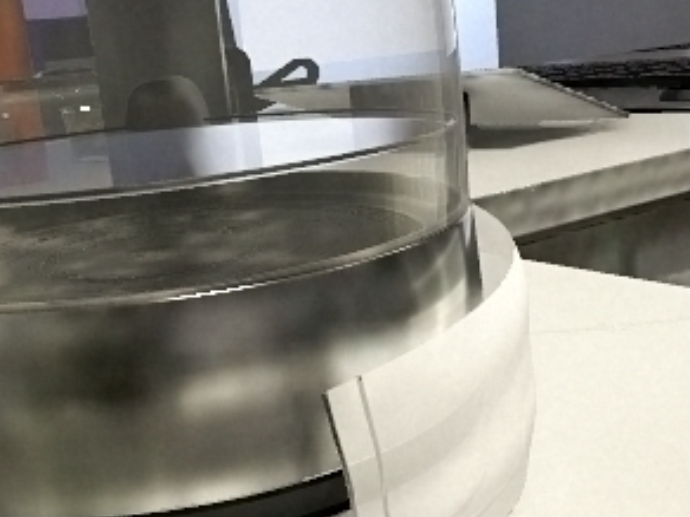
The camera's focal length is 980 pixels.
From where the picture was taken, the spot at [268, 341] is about 6.4 inches away.
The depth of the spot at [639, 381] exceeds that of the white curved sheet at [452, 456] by 3.7 inches.
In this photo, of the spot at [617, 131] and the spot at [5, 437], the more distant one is the spot at [617, 131].
